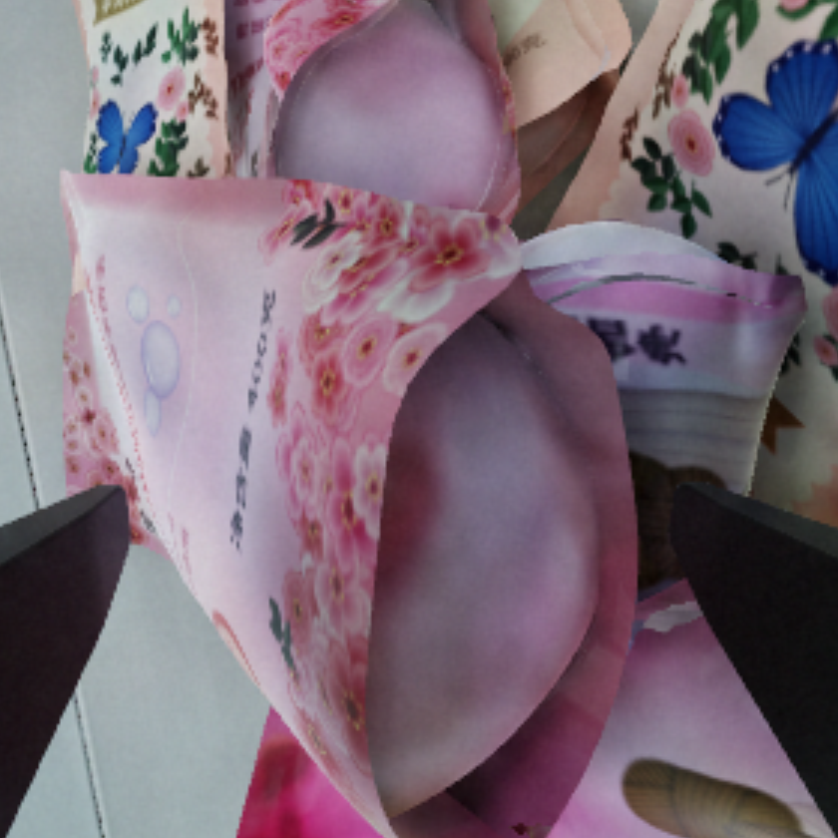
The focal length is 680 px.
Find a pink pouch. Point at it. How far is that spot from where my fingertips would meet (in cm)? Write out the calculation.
Where the fingertips would meet: at (404, 517), depth ≈ 11.0 cm
Pink pouch: at (426, 612), depth ≈ 8.9 cm
Forward = object depth - fingertip depth = 8.9 - 11.0 = -2.1 cm
Right of the fingertips ≈ 0.2 cm
Down from the fingertips ≈ 0.8 cm
Total distance = √(forward² + right² + down²) = √((-2.1)² + 0.2² + 0.8²) = 2.3 cm
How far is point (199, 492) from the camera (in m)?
0.141
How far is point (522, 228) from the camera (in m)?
0.216
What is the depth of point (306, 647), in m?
0.096
